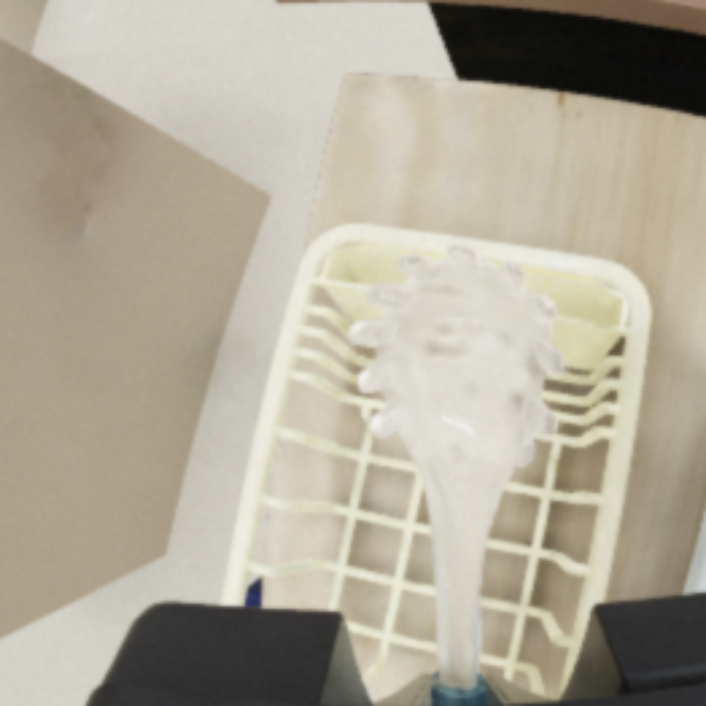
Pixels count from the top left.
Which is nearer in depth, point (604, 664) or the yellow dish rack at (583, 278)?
Point (604, 664)
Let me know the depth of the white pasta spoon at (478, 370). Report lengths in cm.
About 12.0 cm
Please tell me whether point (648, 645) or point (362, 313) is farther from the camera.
Point (362, 313)
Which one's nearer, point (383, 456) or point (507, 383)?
Point (507, 383)
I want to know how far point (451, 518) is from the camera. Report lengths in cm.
About 12.2 cm
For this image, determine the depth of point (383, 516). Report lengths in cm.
About 25.8 cm
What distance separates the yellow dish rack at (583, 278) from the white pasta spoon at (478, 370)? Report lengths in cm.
About 10.7 cm
